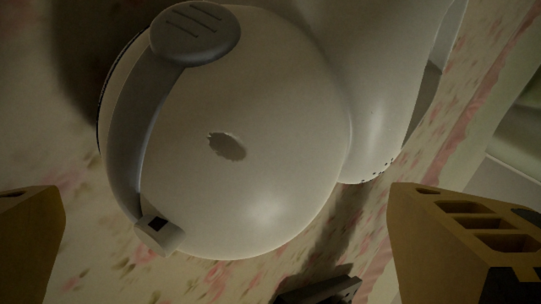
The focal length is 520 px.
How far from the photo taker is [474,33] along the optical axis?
54.9 cm

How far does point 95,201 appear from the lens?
9.01 inches

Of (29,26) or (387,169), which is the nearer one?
(29,26)

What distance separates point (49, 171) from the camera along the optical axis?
198mm

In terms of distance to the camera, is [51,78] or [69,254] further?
[69,254]

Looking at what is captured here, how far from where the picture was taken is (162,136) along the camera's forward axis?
0.492 feet

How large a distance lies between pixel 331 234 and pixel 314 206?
1.238 feet

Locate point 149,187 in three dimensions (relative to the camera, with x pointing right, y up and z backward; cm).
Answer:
(-3.7, -1.1, -15.8)

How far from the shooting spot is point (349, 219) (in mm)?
564

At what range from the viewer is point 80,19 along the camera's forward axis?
17.2 centimetres

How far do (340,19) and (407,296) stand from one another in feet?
0.293

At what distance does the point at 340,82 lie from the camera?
0.176 meters

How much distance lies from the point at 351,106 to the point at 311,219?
0.135 ft

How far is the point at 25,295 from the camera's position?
13.1cm

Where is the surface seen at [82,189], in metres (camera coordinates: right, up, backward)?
(-0.078, -0.016, -0.218)

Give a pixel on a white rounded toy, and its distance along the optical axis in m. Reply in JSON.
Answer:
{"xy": [308, 93], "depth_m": 0.160}

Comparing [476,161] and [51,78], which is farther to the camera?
[476,161]

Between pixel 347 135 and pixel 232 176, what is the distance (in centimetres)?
5.4
